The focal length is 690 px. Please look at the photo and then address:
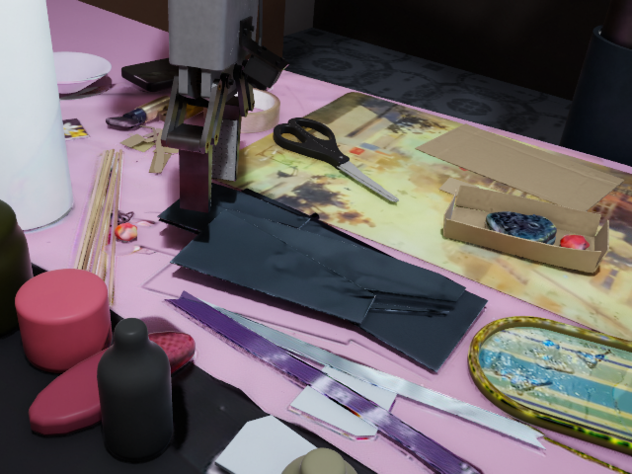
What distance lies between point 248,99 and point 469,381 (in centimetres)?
29.2

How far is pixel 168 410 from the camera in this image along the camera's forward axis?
0.40m

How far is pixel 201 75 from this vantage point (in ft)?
1.58

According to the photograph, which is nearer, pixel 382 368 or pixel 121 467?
pixel 121 467

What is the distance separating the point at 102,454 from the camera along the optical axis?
16.03 inches

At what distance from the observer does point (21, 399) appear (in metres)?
0.44

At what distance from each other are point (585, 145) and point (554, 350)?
451mm

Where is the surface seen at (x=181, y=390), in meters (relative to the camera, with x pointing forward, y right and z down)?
(0.456, -0.090, 0.102)

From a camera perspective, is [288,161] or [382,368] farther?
[288,161]

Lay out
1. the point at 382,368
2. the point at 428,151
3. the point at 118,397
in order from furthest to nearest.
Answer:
1. the point at 428,151
2. the point at 382,368
3. the point at 118,397

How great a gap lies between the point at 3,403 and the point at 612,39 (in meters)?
0.77

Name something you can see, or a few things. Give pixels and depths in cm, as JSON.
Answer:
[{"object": "small white card", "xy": [347, 421], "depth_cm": 44.4}, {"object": "dark card", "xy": [374, 265], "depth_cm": 57.1}, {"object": "striped oval tray", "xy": [595, 369], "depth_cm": 50.3}, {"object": "silver ribbon strip", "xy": [403, 390], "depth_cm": 47.0}]

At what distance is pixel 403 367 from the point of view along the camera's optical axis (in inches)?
19.48

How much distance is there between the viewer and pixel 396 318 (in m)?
0.53

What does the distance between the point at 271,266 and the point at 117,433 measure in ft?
0.66

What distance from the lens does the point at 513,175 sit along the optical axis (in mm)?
769

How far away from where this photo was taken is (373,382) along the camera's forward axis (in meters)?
0.47

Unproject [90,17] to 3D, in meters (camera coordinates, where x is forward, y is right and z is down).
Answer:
(1.163, -0.382, -0.372)
